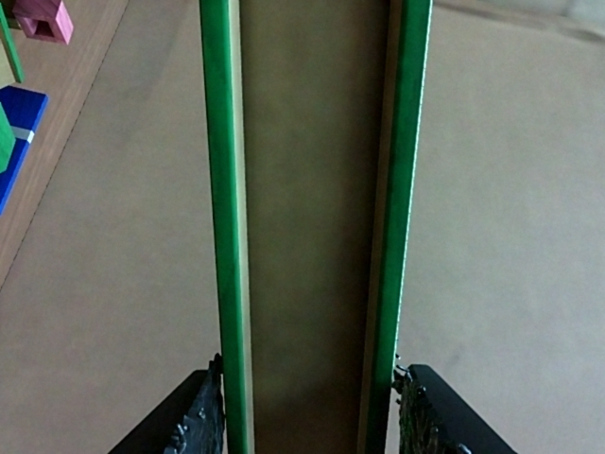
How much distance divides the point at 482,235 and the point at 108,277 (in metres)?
0.398

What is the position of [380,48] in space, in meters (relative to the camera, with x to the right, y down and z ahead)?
(0.010, -0.023, 0.081)

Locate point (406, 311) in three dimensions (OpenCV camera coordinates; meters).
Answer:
(0.103, 0.084, 0.613)

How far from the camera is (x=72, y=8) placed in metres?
0.633

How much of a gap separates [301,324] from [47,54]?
577mm

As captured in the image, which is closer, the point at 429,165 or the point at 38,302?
the point at 38,302

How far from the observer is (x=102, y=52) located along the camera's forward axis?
2.455ft

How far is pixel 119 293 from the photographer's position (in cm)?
58.3

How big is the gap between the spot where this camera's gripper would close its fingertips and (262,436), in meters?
0.011

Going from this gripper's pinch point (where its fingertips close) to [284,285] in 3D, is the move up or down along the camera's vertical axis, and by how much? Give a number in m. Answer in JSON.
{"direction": "up", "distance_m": 0.021}

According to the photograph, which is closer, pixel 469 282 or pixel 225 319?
pixel 225 319

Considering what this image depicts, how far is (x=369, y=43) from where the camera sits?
0.080 meters

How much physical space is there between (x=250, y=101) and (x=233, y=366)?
0.043 m

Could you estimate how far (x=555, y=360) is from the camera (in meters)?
0.604

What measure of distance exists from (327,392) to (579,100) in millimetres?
835

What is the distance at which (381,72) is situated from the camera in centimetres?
8.2

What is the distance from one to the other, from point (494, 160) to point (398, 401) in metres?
0.679

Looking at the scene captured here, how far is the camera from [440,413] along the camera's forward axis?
0.286ft

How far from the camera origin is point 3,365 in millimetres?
531

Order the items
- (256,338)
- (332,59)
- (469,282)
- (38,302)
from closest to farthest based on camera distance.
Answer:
(332,59)
(256,338)
(38,302)
(469,282)

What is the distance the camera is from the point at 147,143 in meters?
0.691

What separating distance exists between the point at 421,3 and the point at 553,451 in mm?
571

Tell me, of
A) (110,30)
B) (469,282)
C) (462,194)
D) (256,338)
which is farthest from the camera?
(110,30)

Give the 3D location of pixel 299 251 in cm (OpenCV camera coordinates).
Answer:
(-0.1, 0.4, 9.5)

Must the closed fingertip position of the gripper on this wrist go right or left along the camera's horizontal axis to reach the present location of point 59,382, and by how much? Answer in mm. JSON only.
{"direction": "left", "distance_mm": 210}

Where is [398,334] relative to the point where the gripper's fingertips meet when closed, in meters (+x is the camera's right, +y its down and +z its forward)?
(0.093, 0.074, 0.486)
